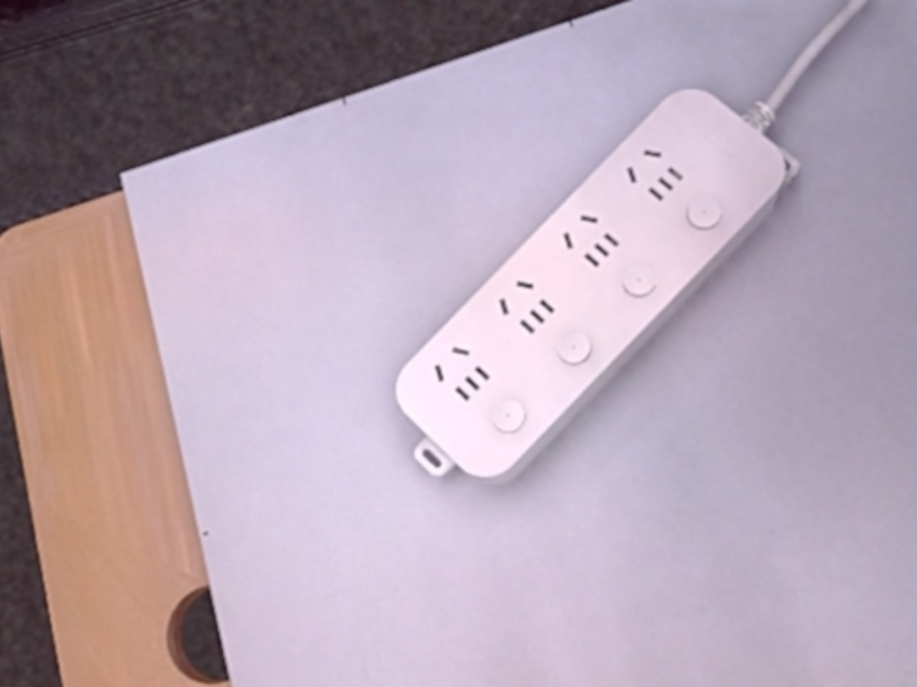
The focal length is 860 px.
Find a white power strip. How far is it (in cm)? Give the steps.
Position in the image: (636, 203)
Edge pixels: (538, 230), (648, 337)
Size in pixels = √((648 - 538)² + (337 - 230)²) = 153 px
Actual size ≈ 7.1 cm
Distance = focal length · actual size / size in pixels = 860 · 7.1 / 153 = 39.9 cm
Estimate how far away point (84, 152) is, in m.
1.201
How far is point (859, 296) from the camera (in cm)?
40.2
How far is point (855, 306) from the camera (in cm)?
40.2
